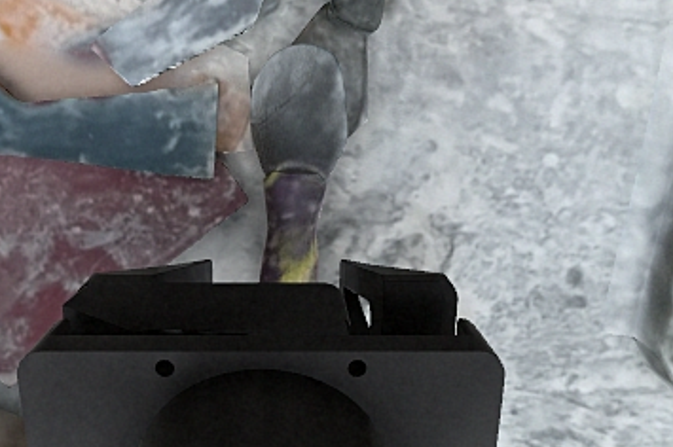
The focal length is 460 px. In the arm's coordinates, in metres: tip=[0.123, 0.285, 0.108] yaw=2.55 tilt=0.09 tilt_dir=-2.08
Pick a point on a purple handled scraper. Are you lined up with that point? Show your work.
Purple handled scraper: pixel (308, 137)
Going straight down, the gripper lands at: (279, 238)
Error right in the picture ≈ 0.016 m
Error up in the picture ≈ 0.055 m
Picture right, in the arm's axes = (cos(yaw), sin(yaw)) = (cos(2.55), sin(2.55)) = (-0.830, 0.558)
Picture up, in the arm's axes = (-sin(yaw), cos(yaw)) = (-0.558, -0.830)
Move = error right × picture right + error up × picture up = 0.016 × (-0.830, 0.558) + 0.055 × (-0.558, -0.830) = (-0.044, -0.037) m
New position = tip + move = (0.123, 0.285) + (-0.044, -0.037) = (0.079, 0.248) m
Distance to move = √((-0.044)² + (-0.037)²) = 0.057 m
Lined up (within 0.02 m)? 0.057 ≥ 0.02, so no
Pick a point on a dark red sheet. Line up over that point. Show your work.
Dark red sheet: pixel (0, 256)
Going straight down, the gripper lands at: (279, 238)
Error right in the picture ≈ -0.157 m
Error up in the picture ≈ -0.012 m
Picture right, in the arm's axes = (cos(yaw), sin(yaw)) = (cos(2.55), sin(2.55)) = (-0.830, 0.558)
Picture up, in the arm's axes = (-sin(yaw), cos(yaw)) = (-0.558, -0.830)
Move = error right × picture right + error up × picture up = -0.157 × (-0.830, 0.558) + (-0.012) × (-0.558, -0.830) = (0.137, -0.078) m
New position = tip + move = (0.123, 0.285) + (0.137, -0.078) = (0.260, 0.207) m
Distance to move = √(0.137² + (-0.078)²) = 0.158 m
Already lined up (within 0.02 m)? 0.158 ≥ 0.02, so no
